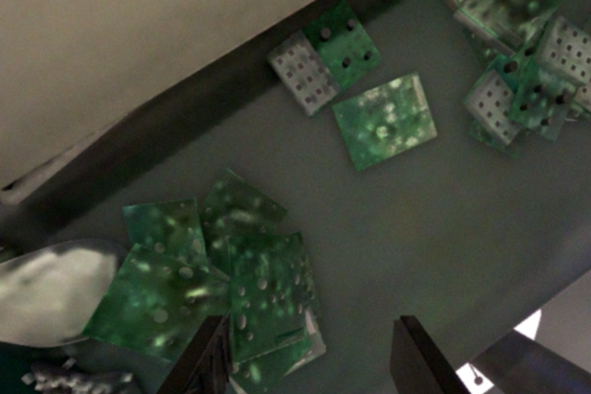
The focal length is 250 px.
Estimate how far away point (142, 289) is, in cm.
15.5
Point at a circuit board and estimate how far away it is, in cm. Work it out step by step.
Location: (380, 124)
Edge pixels: (343, 138), (427, 104)
Size in pixels = √((427 - 343)² + (138 - 104)²) = 91 px
True size ≈ 7.8 cm
Depth = focal length · true size / size in pixels = 250 · 7.8 / 91 = 21.4 cm
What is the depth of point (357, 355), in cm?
24.0
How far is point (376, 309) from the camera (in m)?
0.24
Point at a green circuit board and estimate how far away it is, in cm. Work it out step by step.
Location: (252, 275)
Edge pixels: (262, 235), (270, 351)
Size in pixels = √((270 - 262)² + (351 - 235)²) = 116 px
True size ≈ 7.9 cm
Depth = focal length · true size / size in pixels = 250 · 7.9 / 116 = 17.0 cm
